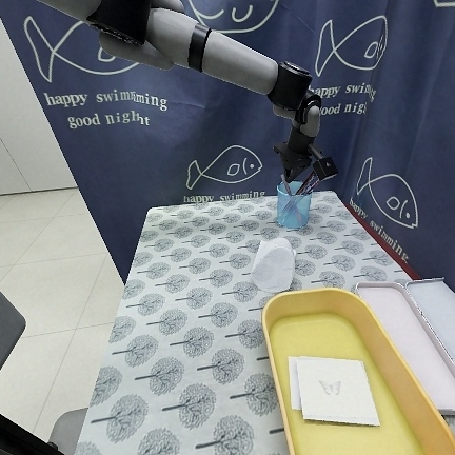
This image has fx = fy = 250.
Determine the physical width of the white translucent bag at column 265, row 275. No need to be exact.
0.09 m.
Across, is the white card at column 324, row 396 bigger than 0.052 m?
Yes.
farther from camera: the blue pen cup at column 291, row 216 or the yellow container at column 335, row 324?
The blue pen cup.
